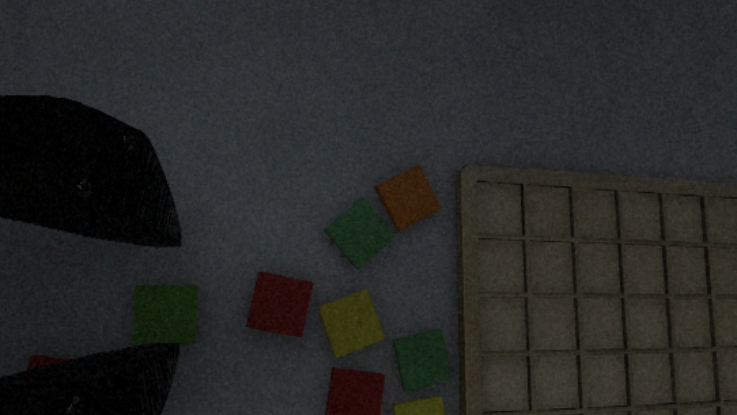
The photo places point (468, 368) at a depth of 27 centimetres.
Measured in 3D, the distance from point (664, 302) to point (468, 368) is 12 centimetres.
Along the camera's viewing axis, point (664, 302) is 31 centimetres out.
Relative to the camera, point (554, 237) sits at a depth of 29 centimetres.
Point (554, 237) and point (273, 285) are 15 centimetres apart.
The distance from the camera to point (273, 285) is 25 centimetres.
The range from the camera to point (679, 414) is 30 centimetres.
